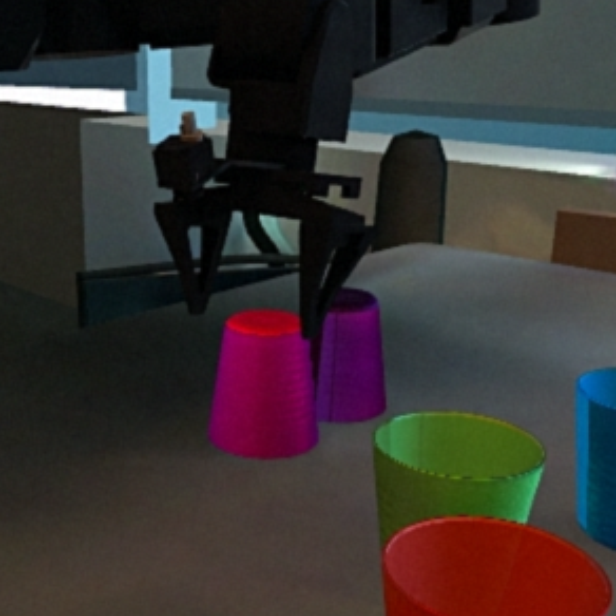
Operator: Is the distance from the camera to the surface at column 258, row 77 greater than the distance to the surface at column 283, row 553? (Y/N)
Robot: Y
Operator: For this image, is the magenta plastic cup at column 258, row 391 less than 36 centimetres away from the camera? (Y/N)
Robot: N
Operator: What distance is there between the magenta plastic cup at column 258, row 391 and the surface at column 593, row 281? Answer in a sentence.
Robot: Measured point to point, the magenta plastic cup at column 258, row 391 and the surface at column 593, row 281 are 60.5 centimetres apart.
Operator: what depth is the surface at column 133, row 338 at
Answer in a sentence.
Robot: In this image, the depth of the surface at column 133, row 338 is roughly 83.0 centimetres.
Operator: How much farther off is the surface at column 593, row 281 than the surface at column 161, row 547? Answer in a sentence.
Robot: Relative to the surface at column 161, row 547, the surface at column 593, row 281 is further back by 60.1 centimetres.
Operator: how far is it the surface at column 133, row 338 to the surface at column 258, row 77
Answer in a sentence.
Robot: The real-world distance between the surface at column 133, row 338 and the surface at column 258, row 77 is approximately 32.3 centimetres.
